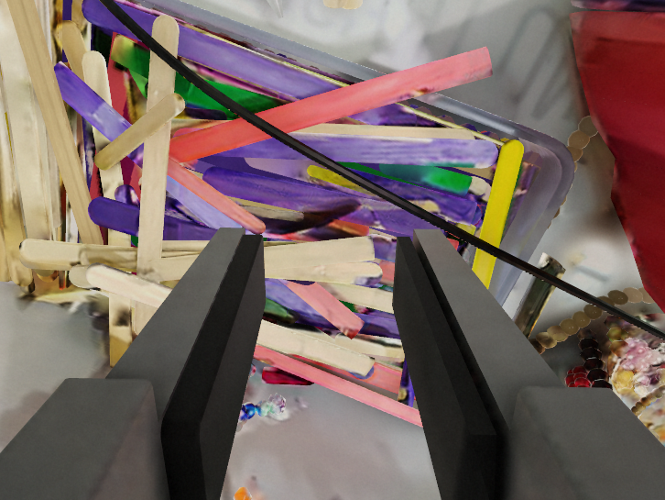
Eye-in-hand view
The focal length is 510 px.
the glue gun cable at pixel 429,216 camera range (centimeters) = 19.9
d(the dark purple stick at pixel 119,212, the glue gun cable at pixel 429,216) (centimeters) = 12.6
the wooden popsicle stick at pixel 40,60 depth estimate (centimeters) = 18.5
